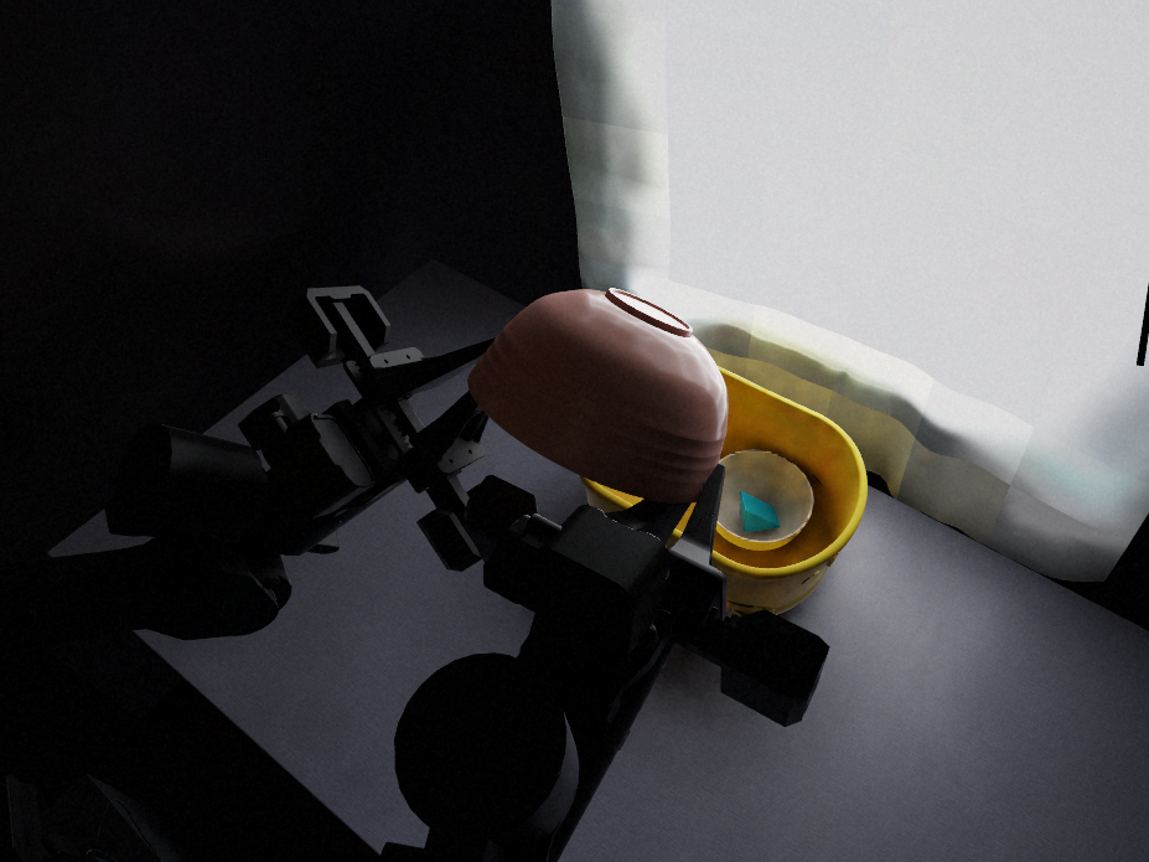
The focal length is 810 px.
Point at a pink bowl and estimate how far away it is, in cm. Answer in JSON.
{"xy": [567, 359], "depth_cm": 39.0}
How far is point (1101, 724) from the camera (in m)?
0.779
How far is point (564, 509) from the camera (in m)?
0.935
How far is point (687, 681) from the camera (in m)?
0.805
